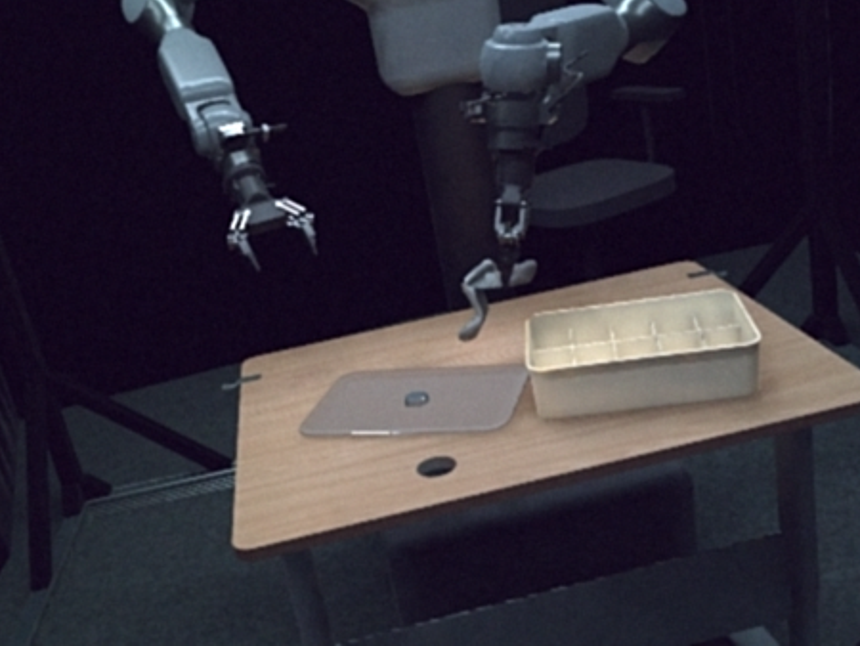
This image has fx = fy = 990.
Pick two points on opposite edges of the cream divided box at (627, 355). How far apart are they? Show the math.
True size ≈ 28.1 cm
Edge pixels: (527, 367), (760, 340)
Size in the image = sqrt((760 - 527)^2 + (367 - 340)^2) = 235 px
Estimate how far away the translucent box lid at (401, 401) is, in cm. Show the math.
True size ≈ 29.5 cm
Edge pixels: (315, 406), (519, 396)
Size in the image = sqrt((519 - 315)^2 + (406 - 396)^2) = 204 px
Distance = focal length * true size / size in the image = 990 * 29.5 / 204 = 143.2 cm
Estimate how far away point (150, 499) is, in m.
2.60
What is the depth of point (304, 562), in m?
1.26
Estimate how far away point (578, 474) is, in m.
1.13
